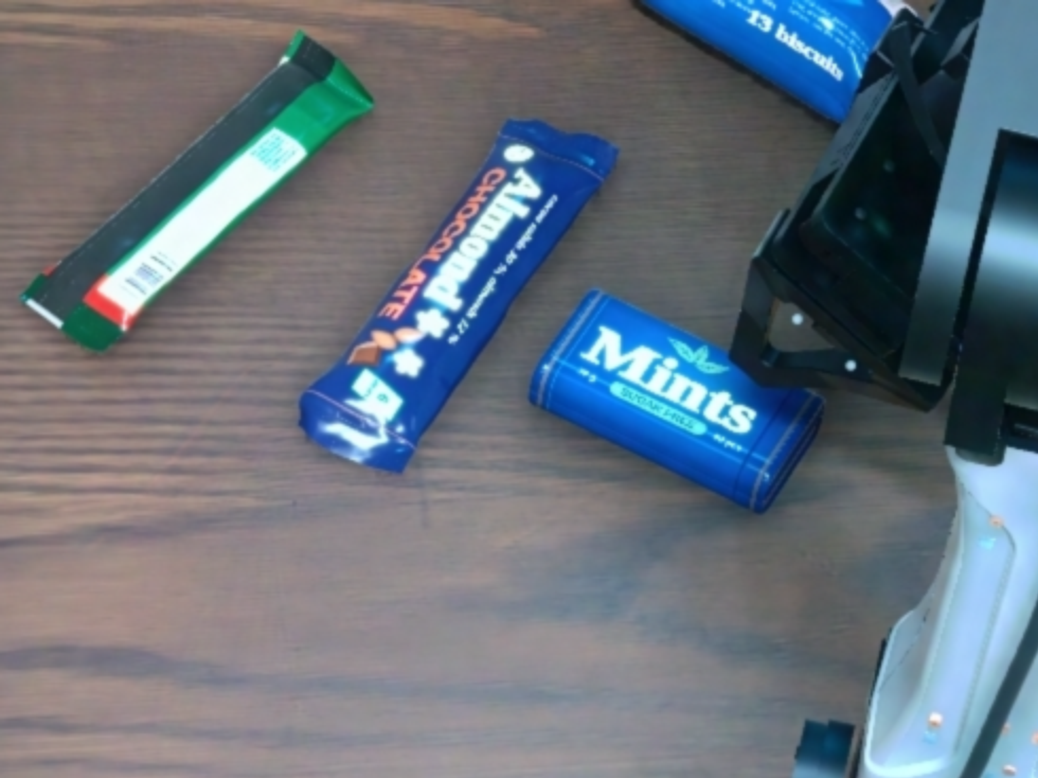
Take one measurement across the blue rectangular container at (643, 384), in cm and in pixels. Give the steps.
Actual size ≈ 8.2 cm
Edges: (554, 341), (800, 460)
Apparent size = √((800 − 554)² + (460 − 341)²) = 273 px
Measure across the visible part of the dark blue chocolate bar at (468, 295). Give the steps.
Actual size ≈ 3.3 cm
Edges: (415, 258), (503, 320)
Apparent size = √((503 − 415)² + (320 − 258)²) = 108 px
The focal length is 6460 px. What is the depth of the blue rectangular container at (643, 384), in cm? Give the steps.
Depth = focal length × actual size ÷ apparent size = 6460 × 8.2 ÷ 273 = 194.0 cm
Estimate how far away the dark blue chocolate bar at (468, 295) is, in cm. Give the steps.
Depth = focal length × actual size ÷ apparent size = 6460 × 3.3 ÷ 108 = 197.4 cm
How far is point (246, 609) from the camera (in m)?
1.881
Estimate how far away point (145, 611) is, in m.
1.876
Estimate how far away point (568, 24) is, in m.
2.038
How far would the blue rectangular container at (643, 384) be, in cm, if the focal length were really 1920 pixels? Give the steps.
Depth = focal length × actual size ÷ apparent size = 1920 × 8.2 ÷ 273 = 57.7 cm
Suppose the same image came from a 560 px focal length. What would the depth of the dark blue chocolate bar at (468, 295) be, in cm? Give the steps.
Depth = focal length × actual size ÷ apparent size = 560 × 3.3 ÷ 108 = 17.1 cm
